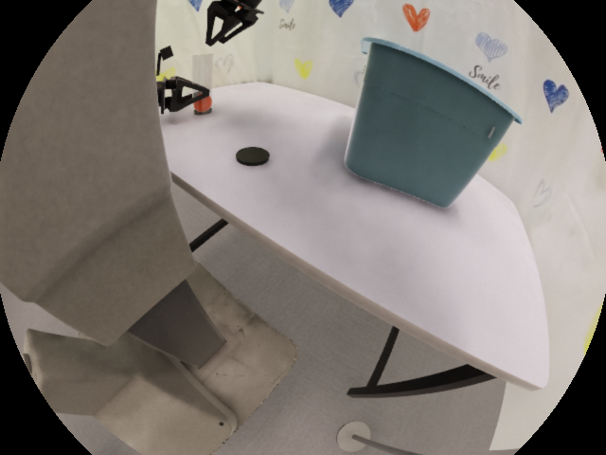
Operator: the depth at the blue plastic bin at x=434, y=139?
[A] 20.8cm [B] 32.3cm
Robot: [A]
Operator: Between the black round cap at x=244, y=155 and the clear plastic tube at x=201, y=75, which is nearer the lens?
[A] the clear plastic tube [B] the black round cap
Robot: [B]
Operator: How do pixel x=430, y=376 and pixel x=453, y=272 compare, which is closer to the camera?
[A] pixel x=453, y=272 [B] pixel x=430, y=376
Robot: [A]
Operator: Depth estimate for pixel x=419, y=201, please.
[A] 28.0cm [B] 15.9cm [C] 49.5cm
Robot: [A]
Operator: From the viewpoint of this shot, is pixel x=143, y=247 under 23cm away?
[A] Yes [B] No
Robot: [A]
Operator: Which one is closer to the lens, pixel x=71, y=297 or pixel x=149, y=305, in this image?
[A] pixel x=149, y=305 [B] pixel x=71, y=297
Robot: [B]
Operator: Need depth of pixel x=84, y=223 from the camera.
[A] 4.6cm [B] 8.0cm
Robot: [B]
